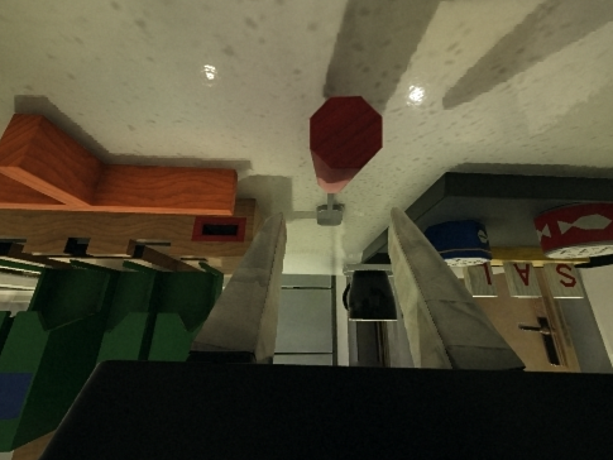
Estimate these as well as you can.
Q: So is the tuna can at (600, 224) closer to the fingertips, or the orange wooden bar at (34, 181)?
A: My pick is the orange wooden bar.
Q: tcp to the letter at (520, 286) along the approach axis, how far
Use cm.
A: It's 12.5 cm.
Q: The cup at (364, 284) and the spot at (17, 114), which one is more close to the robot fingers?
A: The spot at (17, 114) is nearest.
